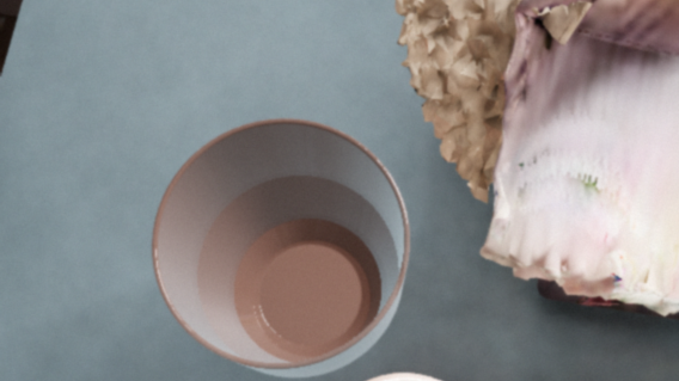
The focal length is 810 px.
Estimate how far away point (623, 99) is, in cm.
21.1
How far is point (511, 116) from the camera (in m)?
0.208
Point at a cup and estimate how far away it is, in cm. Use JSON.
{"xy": [303, 231], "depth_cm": 28.4}
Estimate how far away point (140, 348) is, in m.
0.287
